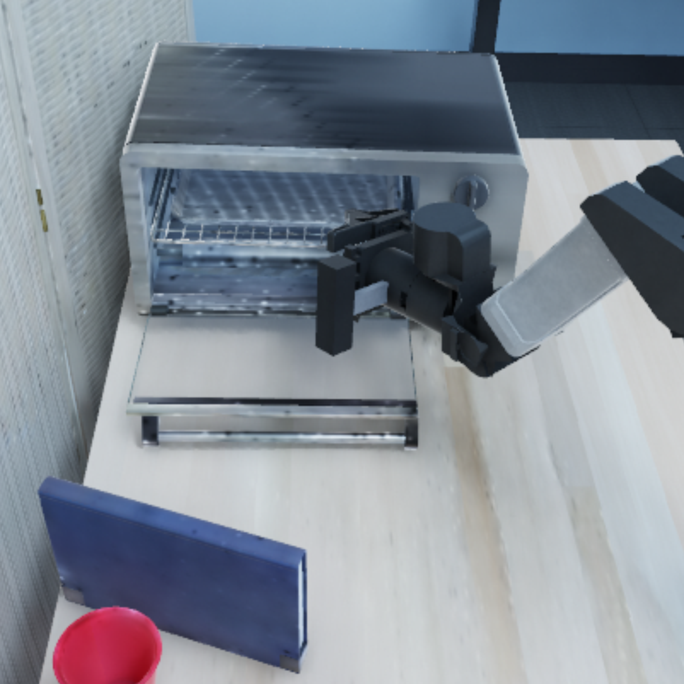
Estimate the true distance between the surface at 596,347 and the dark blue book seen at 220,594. My estimate is 55.8 cm.
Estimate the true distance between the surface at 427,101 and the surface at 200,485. My estimate is 49.0 cm.
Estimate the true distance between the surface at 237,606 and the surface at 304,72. My estimate is 64.2 cm.
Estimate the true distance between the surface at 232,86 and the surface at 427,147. My estimate is 24.2 cm.
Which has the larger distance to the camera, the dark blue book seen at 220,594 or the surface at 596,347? the surface at 596,347
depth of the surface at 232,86 115.4 cm from the camera.
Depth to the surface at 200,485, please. Around 99.4 cm.
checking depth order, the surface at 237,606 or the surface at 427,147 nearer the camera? The surface at 237,606 is closest.
